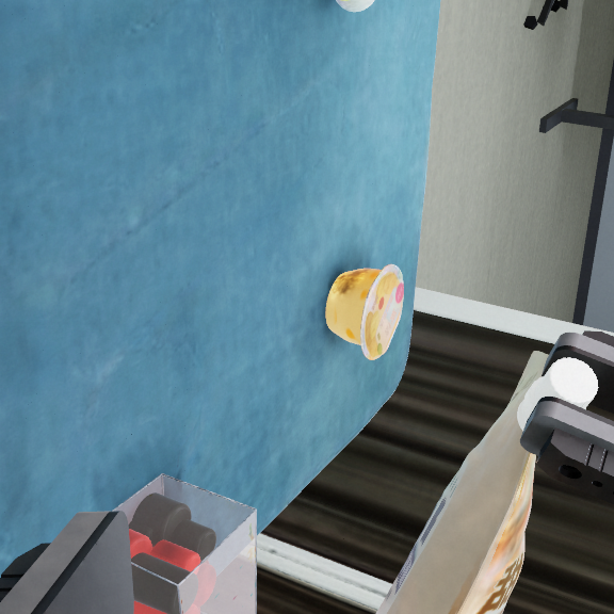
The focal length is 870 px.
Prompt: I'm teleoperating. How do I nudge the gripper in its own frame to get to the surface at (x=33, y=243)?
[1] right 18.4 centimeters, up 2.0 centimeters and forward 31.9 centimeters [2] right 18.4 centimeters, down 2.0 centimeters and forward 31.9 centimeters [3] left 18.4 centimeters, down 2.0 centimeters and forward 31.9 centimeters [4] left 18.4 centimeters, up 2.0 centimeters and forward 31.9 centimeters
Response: 4

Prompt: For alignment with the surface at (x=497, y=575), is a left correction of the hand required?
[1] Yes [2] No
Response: 2

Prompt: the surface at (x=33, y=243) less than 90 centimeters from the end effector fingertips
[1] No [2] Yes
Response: 2

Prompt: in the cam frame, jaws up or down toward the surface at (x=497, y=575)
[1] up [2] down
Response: 2

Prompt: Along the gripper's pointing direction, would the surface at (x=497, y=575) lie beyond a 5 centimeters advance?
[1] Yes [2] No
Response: 1

